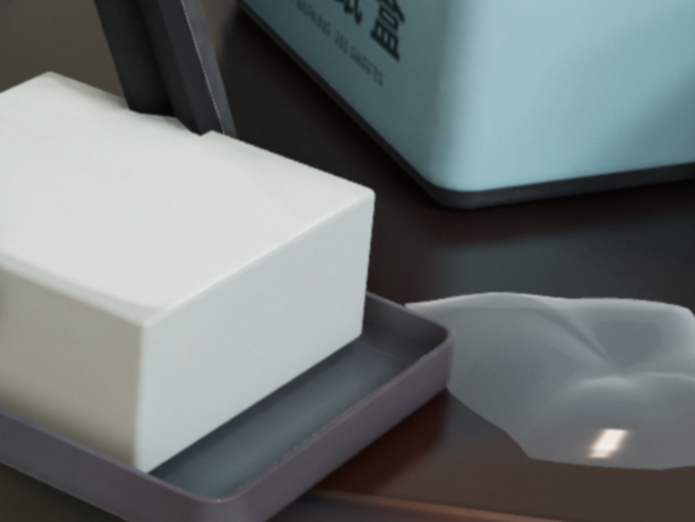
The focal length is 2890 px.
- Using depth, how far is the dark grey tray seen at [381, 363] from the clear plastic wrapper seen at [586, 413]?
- 5.4 centimetres.
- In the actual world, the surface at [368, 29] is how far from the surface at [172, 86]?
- 11.1 centimetres.
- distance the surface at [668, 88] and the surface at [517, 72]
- 5.0 centimetres.
